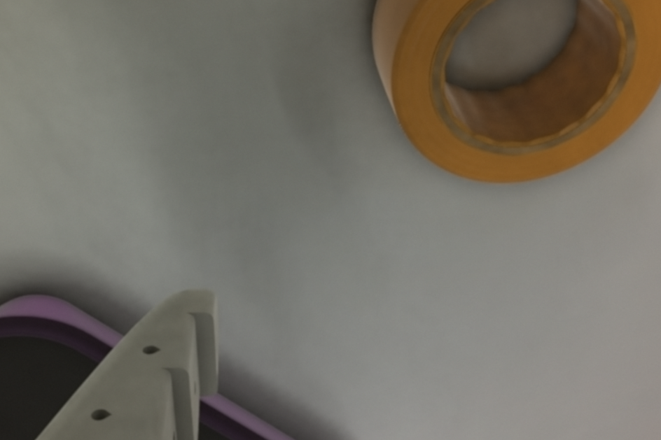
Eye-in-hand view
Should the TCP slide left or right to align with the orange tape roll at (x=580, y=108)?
Right
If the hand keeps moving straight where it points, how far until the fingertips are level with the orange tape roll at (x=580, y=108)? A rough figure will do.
Approx. 4 centimeters
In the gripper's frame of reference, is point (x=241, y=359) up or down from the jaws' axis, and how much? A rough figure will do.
6 centimeters down
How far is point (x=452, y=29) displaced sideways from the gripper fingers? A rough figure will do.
2 centimeters to the right
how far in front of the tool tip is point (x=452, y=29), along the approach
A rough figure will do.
Approx. 4 centimeters
